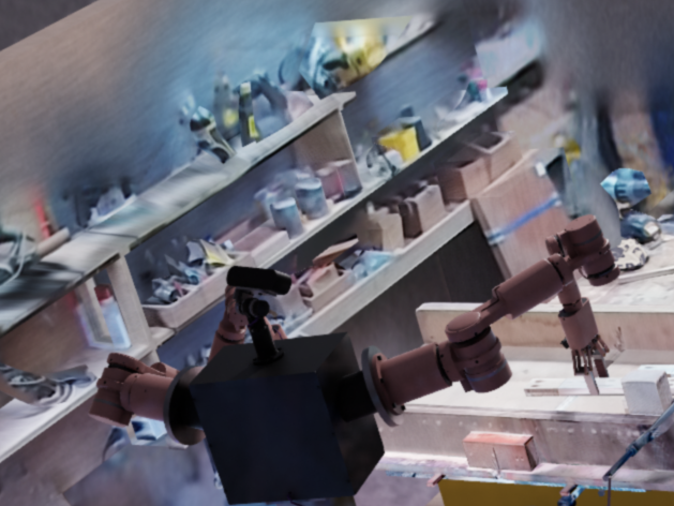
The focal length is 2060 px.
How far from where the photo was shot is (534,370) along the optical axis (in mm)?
4843

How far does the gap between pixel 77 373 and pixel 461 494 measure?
3.889 ft

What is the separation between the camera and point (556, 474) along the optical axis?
14.170 ft

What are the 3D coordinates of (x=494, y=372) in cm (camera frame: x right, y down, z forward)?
(30.7, 23.3, 401.7)

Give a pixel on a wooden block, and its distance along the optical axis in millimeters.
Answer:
(647,389), 4201 millimeters

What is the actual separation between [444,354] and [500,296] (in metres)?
0.158

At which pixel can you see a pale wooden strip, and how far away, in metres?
(581, 388), 4.457 metres

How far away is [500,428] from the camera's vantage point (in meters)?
4.413

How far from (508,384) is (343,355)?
788mm

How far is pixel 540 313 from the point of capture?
4.912m

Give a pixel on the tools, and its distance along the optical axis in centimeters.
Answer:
(281, 114), 600.9 centimeters

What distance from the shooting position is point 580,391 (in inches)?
175.71

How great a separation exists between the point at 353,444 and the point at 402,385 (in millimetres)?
176

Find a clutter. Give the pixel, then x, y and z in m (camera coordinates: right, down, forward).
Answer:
[379,154], at (0.130, -0.298, 6.258)

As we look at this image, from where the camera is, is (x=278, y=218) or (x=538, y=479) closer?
(x=538, y=479)

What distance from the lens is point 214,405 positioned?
4140 millimetres

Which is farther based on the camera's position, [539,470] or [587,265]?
[539,470]

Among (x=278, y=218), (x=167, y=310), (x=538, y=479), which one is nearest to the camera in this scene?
(x=538, y=479)

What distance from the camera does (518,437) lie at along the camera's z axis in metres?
4.377

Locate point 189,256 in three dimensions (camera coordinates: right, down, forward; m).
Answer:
(-0.412, 0.010, 5.739)

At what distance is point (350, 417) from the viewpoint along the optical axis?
409.4cm
